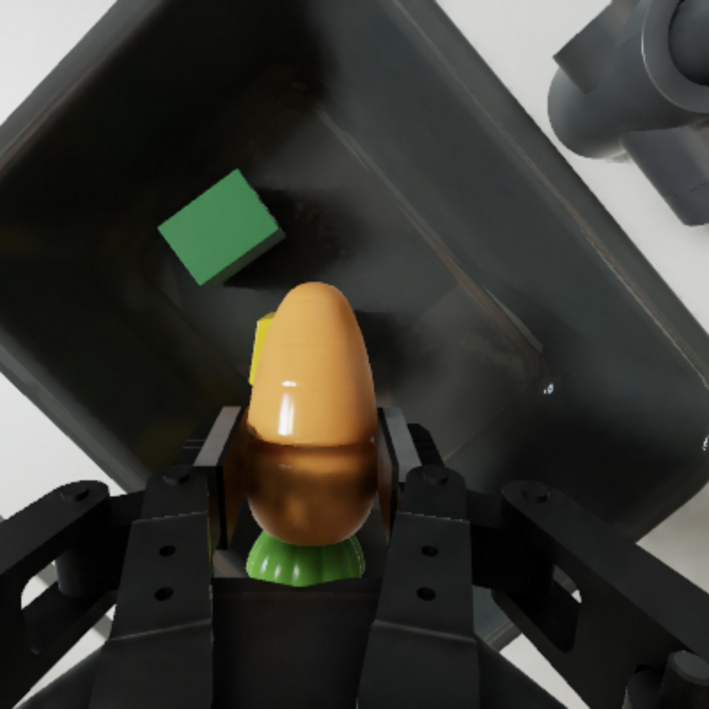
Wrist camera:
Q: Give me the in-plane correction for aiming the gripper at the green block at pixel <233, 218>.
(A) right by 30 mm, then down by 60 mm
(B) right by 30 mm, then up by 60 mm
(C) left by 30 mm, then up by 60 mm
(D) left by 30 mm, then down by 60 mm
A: C
